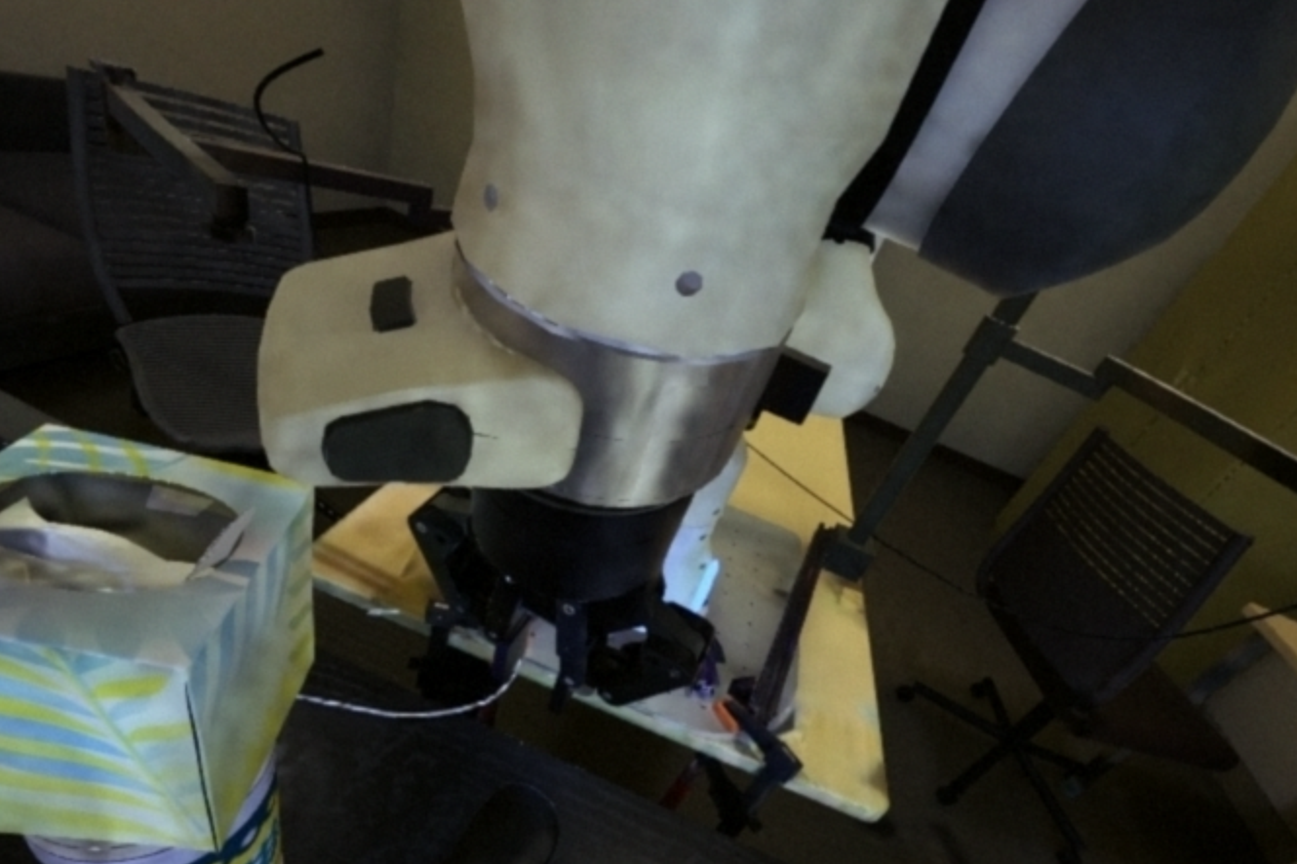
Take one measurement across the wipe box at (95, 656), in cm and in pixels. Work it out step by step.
Physical size: about 16.8 cm
Opposite edges: (79, 838), (116, 439)
Size in the image = sqrt((116 - 79)^2 + (838 - 439)^2) = 401 px
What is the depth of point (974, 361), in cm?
77.0
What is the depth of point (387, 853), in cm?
47.7
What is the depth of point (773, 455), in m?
1.24
